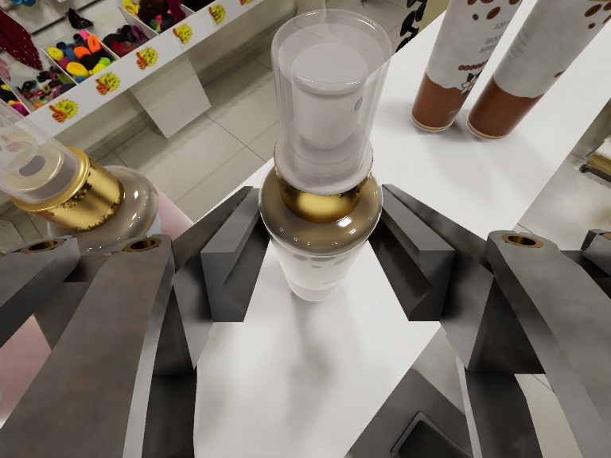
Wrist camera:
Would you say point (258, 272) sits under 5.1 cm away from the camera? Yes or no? no
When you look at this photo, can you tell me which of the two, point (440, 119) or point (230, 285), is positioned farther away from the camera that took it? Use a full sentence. Between point (440, 119) and point (230, 285), the object deeper in the scene is point (440, 119).
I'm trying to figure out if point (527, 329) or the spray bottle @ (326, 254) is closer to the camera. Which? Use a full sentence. Of point (527, 329) and the spray bottle @ (326, 254), nearest the camera position is point (527, 329).
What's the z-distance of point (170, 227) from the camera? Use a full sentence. Looking through the camera, point (170, 227) is about 12.1 cm away.
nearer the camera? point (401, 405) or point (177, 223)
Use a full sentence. Between point (401, 405) and point (177, 223), the one more in the foreground is point (177, 223).
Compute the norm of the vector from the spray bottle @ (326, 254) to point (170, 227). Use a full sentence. The estimated distance from point (170, 227) to the spray bottle @ (326, 254) is 7.9 cm.
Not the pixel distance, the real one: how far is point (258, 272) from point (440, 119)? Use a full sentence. Point (440, 119) lies at a distance from point (258, 272) of about 23.7 cm.
